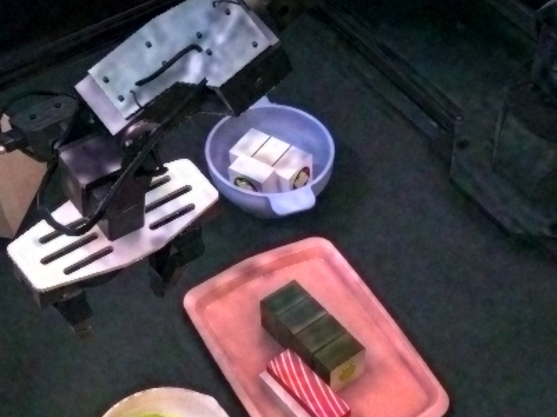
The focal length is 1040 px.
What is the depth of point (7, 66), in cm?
106.7
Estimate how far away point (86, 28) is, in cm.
109.9
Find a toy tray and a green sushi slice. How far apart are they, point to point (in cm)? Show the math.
Toy tray: at (404, 381), depth ≈ 87.2 cm
Green sushi slice: at (307, 314), depth ≈ 86.4 cm
Offset across the image ≈ 9.9 cm
Depth offset = 87.2 - 86.4 = 0.8 cm
Total distance = sqrt(offset across the image^2 + depth offset^2) = sqrt(9.9^2 + 0.8^2) = 9.9 cm
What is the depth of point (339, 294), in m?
0.924
